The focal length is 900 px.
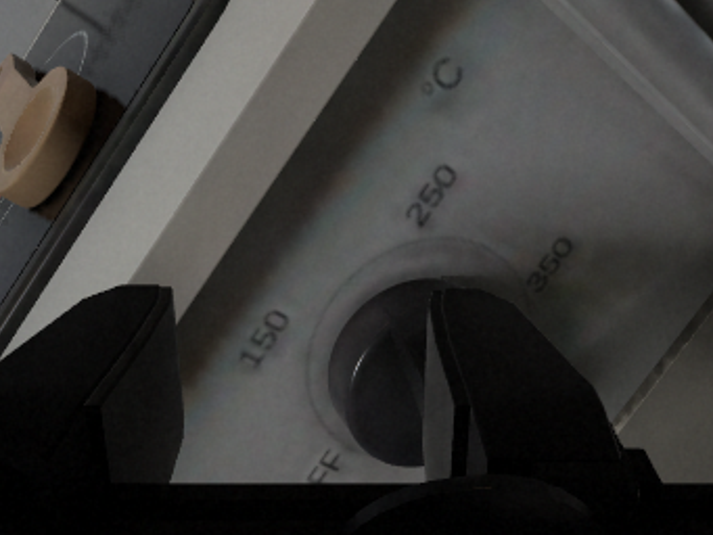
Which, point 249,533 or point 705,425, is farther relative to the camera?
point 705,425

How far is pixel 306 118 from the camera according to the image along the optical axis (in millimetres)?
153

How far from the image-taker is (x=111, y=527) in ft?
0.285

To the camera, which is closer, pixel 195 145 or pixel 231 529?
pixel 231 529

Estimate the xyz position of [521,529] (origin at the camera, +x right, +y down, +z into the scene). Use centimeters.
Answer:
(1.4, 2.2, 7.4)

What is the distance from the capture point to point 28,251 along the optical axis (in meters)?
0.199

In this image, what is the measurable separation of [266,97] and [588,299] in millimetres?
94

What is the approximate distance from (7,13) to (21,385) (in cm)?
32.6

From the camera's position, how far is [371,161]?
171 mm

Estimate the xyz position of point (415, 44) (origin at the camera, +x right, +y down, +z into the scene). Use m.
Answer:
(0.011, -0.041, 0.166)

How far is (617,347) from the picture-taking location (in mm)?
213

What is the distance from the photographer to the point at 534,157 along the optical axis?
0.604 feet

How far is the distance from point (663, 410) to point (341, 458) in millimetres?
87

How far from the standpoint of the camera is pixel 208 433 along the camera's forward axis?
0.180m

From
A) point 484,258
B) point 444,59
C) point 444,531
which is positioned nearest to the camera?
point 444,531

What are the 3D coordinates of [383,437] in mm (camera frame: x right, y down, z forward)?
(5, 34, 180)

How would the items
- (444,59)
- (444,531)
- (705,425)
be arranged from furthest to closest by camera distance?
1. (705,425)
2. (444,59)
3. (444,531)

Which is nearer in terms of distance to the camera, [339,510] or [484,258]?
[339,510]

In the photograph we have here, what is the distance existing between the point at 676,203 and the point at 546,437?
0.133 meters

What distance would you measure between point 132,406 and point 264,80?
66mm

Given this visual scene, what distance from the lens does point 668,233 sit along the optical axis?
205 mm

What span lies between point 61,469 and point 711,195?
0.166 meters

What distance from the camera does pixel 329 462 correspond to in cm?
19.4
